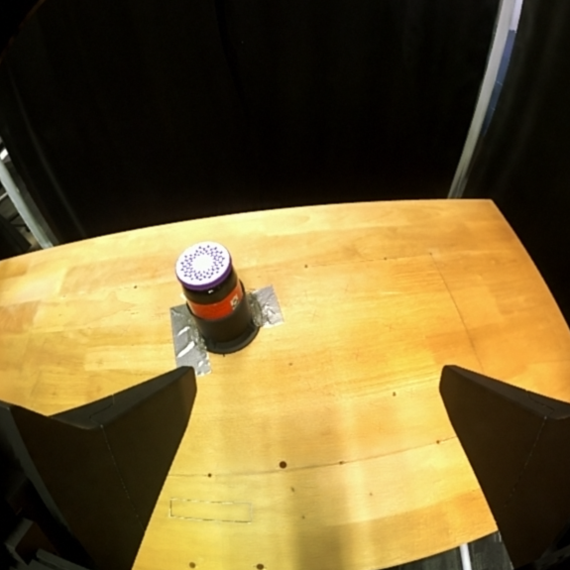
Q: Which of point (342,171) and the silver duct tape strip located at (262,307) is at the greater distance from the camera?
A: point (342,171)
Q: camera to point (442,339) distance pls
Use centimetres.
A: 43.2 cm
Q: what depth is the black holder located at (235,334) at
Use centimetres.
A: 43.1 cm
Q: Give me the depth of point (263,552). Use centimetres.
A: 28.1 cm
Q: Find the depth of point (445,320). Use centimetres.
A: 45.0 cm
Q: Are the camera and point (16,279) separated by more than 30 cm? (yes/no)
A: yes
